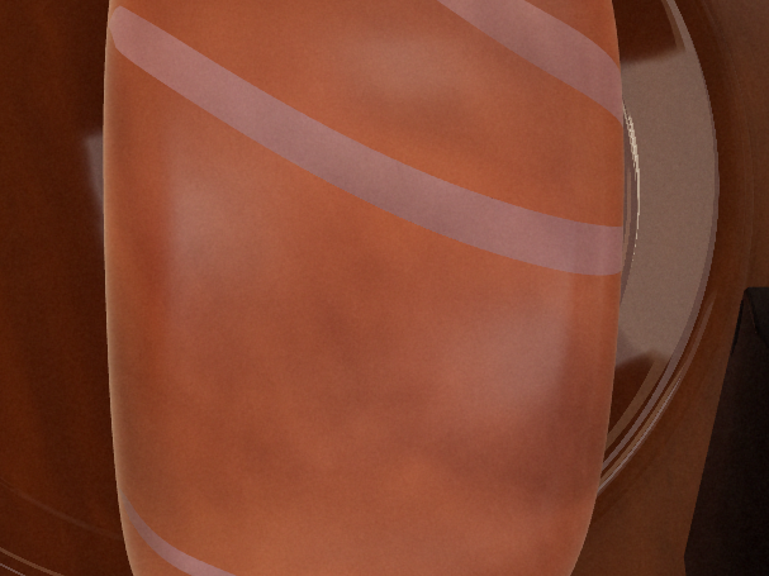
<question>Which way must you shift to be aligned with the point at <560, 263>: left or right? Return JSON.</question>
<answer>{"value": "right"}</answer>
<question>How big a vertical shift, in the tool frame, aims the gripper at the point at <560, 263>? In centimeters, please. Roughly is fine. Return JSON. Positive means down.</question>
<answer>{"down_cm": -1}</answer>
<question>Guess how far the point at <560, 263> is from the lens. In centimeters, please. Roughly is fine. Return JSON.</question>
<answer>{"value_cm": 8}</answer>
